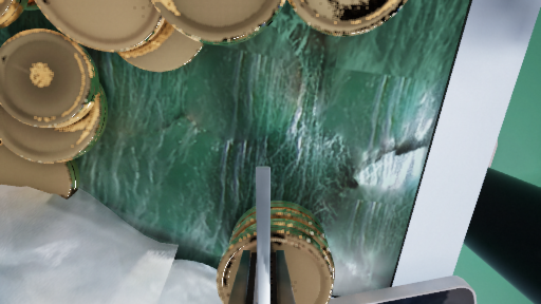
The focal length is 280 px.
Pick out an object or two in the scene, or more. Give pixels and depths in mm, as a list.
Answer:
- round flat disc (31, 72): 173 mm

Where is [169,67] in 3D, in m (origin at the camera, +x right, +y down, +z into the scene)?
(-0.068, -0.057, 0.187)

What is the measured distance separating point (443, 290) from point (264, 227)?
0.160m

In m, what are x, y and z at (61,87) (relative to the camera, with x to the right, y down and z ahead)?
(-0.130, -0.041, 0.174)

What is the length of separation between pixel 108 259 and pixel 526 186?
0.674m

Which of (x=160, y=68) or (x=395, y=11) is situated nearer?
(x=395, y=11)

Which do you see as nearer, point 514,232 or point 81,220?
point 81,220

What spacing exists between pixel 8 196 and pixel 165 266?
0.121m

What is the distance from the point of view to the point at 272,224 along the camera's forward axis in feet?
0.582

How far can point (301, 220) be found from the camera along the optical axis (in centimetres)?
18.7

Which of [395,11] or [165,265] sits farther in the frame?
[165,265]

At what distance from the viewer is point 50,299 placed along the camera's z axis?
175mm

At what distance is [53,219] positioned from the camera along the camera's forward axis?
193 millimetres

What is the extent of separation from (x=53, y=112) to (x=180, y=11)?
0.108 metres

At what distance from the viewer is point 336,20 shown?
0.155 metres

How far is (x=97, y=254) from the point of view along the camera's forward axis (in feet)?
0.645

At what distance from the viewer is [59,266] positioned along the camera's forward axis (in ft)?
0.601

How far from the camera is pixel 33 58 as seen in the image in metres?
0.172
